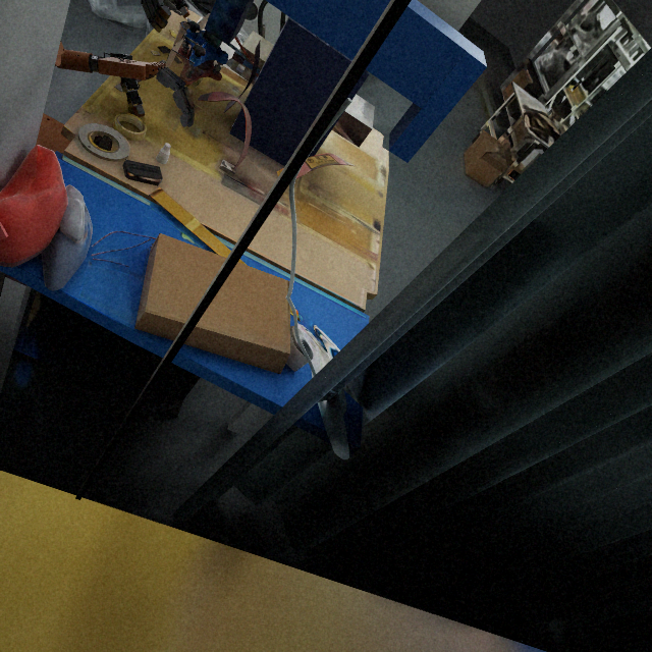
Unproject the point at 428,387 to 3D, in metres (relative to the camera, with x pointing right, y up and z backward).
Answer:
(0.269, -0.162, -1.447)

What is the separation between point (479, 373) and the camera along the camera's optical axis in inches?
52.54

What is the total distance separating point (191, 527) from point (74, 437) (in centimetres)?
49.0

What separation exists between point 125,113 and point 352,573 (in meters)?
1.773

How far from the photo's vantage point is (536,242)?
3.535 feet

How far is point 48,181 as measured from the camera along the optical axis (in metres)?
1.173

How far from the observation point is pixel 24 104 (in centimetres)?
108.3

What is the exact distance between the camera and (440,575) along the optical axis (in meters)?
2.129

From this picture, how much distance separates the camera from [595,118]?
734mm

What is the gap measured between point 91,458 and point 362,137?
1478 mm

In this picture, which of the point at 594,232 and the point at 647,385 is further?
the point at 647,385

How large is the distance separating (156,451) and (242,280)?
0.876 m

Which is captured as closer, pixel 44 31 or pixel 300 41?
pixel 44 31

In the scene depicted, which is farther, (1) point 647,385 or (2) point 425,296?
(1) point 647,385

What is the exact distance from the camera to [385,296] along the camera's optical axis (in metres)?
3.234

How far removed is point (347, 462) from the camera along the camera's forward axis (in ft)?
5.616

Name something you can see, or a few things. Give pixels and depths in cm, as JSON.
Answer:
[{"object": "red plastic bag", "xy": [28, 214], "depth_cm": 111.4}, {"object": "grey plastic bag", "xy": [71, 229], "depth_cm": 121.1}, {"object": "black block", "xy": [146, 172], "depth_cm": 152.7}, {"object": "yellow strip", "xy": [184, 219], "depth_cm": 152.7}, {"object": "flat light grey ring", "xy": [121, 144], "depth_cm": 155.2}]

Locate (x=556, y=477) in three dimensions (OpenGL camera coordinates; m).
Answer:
(0.621, -0.407, -1.486)
